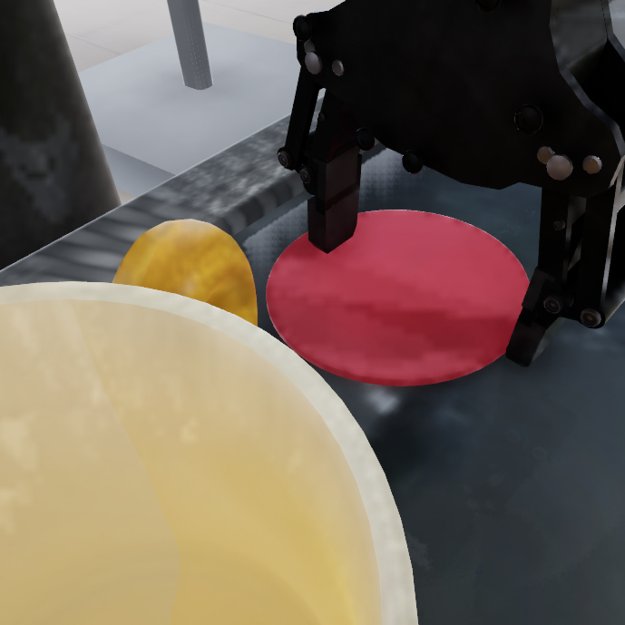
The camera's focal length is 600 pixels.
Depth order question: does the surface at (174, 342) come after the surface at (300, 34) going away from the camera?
no

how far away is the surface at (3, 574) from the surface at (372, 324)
around 0.120 metres

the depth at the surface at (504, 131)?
around 0.137 metres

